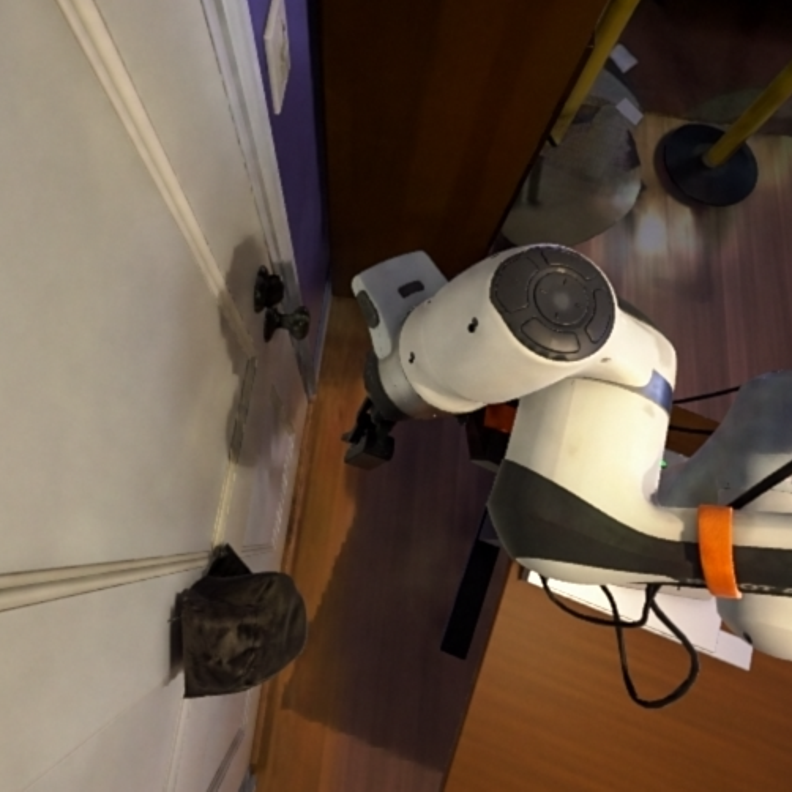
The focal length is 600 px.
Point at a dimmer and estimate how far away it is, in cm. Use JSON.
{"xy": [273, 22], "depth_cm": 63.9}
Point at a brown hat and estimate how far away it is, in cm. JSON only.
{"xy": [237, 639], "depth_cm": 56.0}
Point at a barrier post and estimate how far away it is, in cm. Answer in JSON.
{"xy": [713, 155], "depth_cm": 211.2}
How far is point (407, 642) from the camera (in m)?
1.60
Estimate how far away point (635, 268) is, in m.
2.02
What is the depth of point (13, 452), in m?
0.29
